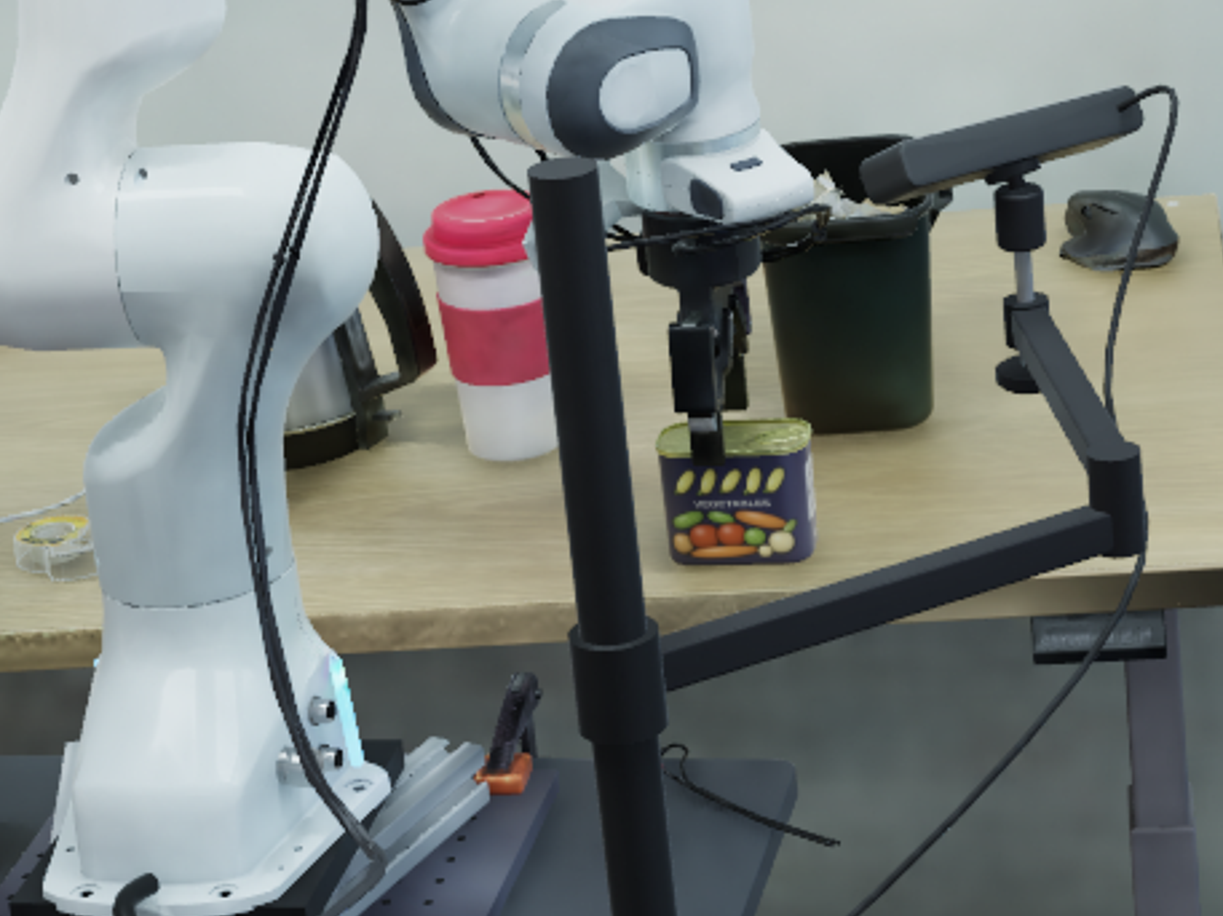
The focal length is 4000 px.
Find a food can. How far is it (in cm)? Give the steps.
Position in the image: (750, 526)
Edge pixels: (663, 495), (813, 490)
Size in pixels = sqrt((813 - 663)^2 + (495 - 490)^2) = 150 px
True size ≈ 9.7 cm
Distance = focal length * true size / size in pixels = 4000 * 9.7 / 150 = 258.7 cm
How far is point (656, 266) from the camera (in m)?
2.536
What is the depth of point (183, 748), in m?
2.184
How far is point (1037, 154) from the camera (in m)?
2.219
